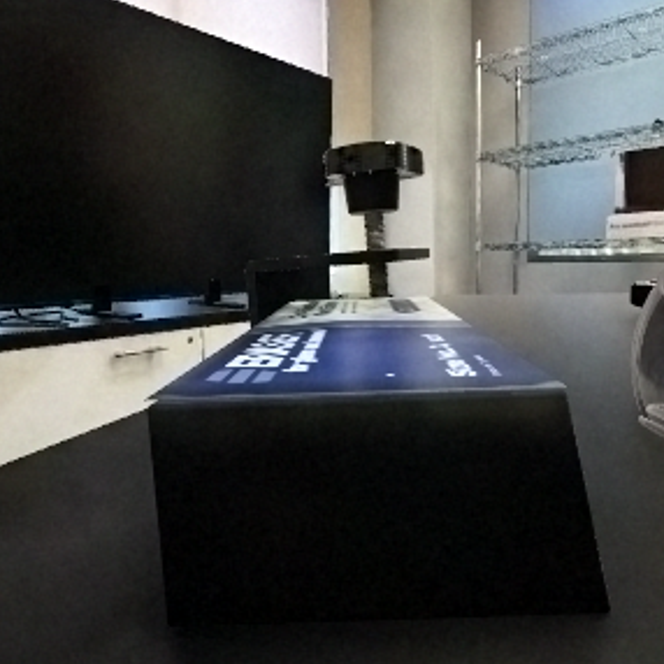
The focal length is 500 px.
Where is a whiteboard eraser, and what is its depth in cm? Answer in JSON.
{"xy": [386, 458], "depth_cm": 5.7}
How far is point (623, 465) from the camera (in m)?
0.100
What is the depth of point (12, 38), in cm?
121.9
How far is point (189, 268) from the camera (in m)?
1.628
